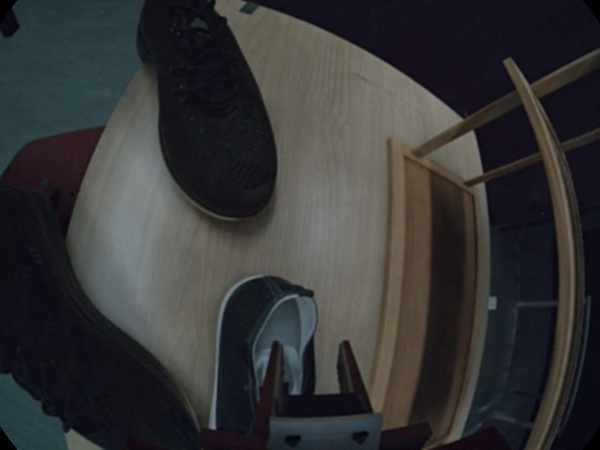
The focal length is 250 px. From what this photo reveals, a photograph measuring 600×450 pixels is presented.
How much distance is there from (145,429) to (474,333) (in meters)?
0.44

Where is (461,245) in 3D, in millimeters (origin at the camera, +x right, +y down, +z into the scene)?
(247, 31, 327)

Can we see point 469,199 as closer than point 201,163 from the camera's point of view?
No

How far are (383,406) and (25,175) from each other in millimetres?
856

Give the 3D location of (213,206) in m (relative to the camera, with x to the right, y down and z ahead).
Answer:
(-0.061, -0.013, 0.168)

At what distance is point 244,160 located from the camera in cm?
16.2

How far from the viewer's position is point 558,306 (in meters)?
0.09

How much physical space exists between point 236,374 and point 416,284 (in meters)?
0.23

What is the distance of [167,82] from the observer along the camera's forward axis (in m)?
0.14

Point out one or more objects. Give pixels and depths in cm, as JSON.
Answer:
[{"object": "black sneaker", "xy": [219, 175], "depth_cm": 15.7}]

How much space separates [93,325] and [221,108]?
0.18m

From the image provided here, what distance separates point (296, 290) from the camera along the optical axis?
136 millimetres

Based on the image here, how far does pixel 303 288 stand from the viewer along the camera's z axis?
141 millimetres

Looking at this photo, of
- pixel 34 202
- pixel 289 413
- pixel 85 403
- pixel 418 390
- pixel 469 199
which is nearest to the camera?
pixel 289 413

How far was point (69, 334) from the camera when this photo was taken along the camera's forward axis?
90mm

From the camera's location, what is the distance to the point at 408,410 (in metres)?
0.24

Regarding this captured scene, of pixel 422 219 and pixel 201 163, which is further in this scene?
pixel 422 219

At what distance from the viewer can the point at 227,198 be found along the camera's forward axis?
0.529 ft
